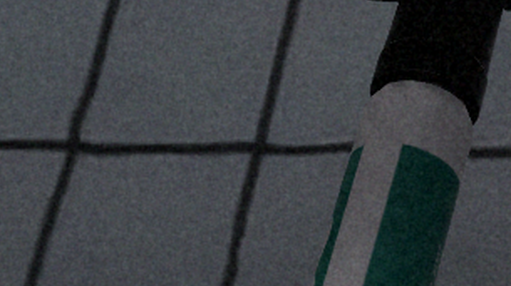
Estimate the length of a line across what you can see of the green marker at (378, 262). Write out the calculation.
Real size: about 1.6 cm
Opposite edges: (323, 246), (435, 279)
Size in the image = sqrt((435 - 323)^2 + (279 - 246)^2) = 117 px
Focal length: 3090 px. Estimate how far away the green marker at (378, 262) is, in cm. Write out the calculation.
Depth = focal length * real size / size in the image = 3090 * 1.6 / 117 = 42.3 cm
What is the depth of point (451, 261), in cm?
57.3
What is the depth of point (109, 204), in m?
0.599
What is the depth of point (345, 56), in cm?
61.6
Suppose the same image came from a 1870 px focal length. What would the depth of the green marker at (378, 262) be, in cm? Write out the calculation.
Depth = focal length * real size / size in the image = 1870 * 1.6 / 117 = 25.6 cm
